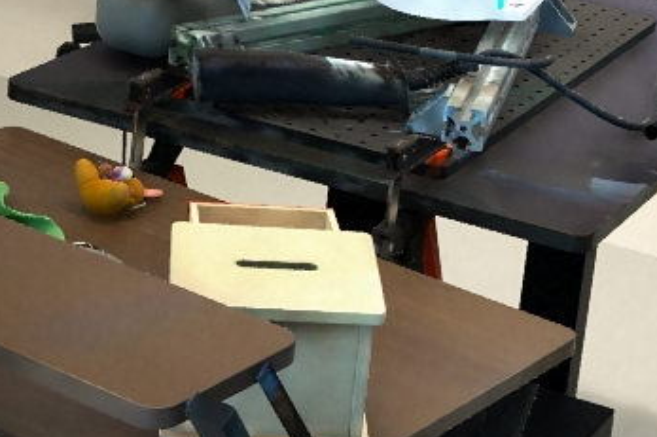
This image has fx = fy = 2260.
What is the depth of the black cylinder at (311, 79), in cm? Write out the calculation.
Real span ≈ 22.6 cm
Edges: (191, 76), (433, 84)
Span in pixels = √((433 − 191)² + (84 − 76)²) = 242 px
Depth = focal length × real span / span in pixels = 2260 × 22.6 / 242 = 211.1 cm
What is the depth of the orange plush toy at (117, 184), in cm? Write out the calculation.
Real span ≈ 4.3 cm
Edges: (112, 213), (121, 166)
Span in pixels = √((121 − 112)² + (213 − 166)²) = 48 px
Depth = focal length × real span / span in pixels = 2260 × 4.3 / 48 = 202.5 cm
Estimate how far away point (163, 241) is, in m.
1.91
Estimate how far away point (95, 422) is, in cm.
159.4
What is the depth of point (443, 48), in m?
2.38
